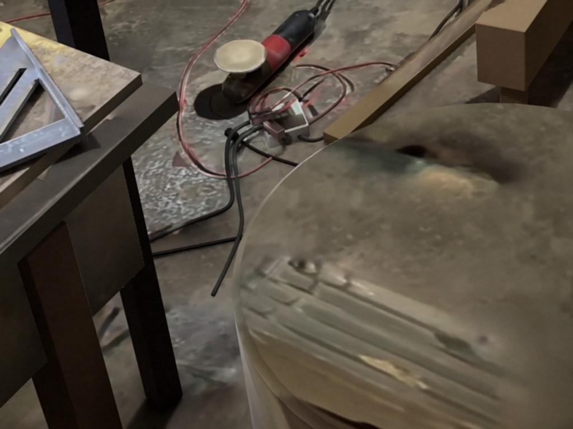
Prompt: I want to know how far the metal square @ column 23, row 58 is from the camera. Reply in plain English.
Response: In camera coordinates, the metal square @ column 23, row 58 has a depth of 126 centimetres.

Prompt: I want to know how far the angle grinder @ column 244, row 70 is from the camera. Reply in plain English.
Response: In camera coordinates, the angle grinder @ column 244, row 70 has a depth of 252 centimetres.

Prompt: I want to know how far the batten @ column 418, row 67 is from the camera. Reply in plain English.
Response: In camera coordinates, the batten @ column 418, row 67 has a depth of 258 centimetres.

